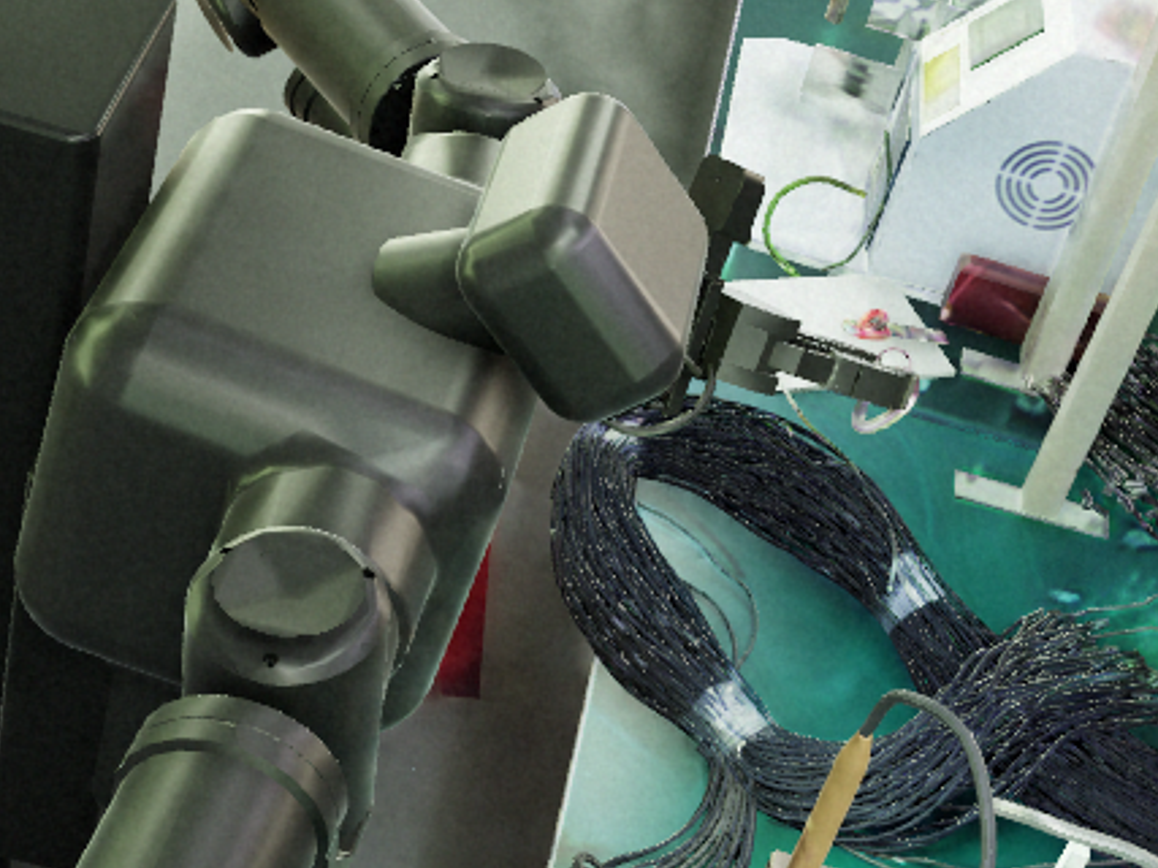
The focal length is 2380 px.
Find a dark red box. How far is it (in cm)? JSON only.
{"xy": [985, 280], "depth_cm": 213.8}
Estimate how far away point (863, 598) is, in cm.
184.0
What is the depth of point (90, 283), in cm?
114.6
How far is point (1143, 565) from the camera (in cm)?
199.6
